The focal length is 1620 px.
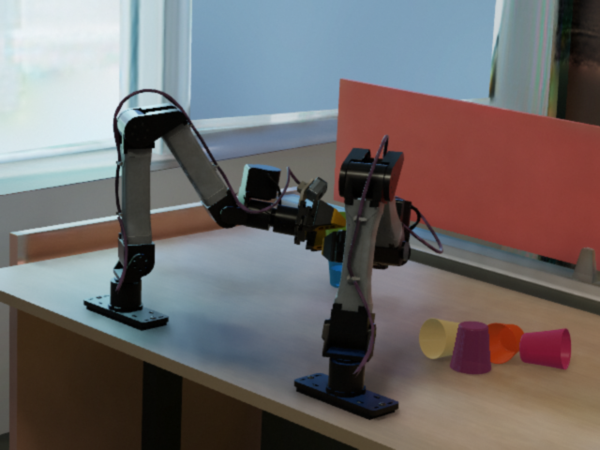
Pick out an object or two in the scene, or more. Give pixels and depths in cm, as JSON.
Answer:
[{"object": "magenta plastic cup", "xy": [536, 344], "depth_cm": 305.5}, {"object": "purple plastic cup", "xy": [478, 352], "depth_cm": 301.1}]

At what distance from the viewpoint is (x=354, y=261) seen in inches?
110.62

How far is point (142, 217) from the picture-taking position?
126.27 inches

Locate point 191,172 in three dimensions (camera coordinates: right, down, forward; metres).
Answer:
(-0.214, -0.103, 3.212)

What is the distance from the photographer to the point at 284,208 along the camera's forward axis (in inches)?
129.08

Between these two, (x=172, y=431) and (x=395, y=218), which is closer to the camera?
(x=395, y=218)

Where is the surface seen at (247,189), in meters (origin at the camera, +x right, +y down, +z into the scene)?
(-0.105, -0.071, 3.261)

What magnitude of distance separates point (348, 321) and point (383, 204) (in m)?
0.22

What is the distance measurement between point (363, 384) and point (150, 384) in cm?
109.7

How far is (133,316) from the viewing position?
3.21m

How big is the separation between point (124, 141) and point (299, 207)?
14.87 inches

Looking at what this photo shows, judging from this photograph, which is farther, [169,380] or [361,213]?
[169,380]

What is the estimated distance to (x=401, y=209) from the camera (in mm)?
3090

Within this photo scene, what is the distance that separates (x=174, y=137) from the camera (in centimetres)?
317.7

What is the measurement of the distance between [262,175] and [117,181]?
0.954ft

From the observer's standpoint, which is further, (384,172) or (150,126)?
(150,126)

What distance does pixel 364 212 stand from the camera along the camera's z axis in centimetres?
281.1

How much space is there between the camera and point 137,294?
3.24 metres
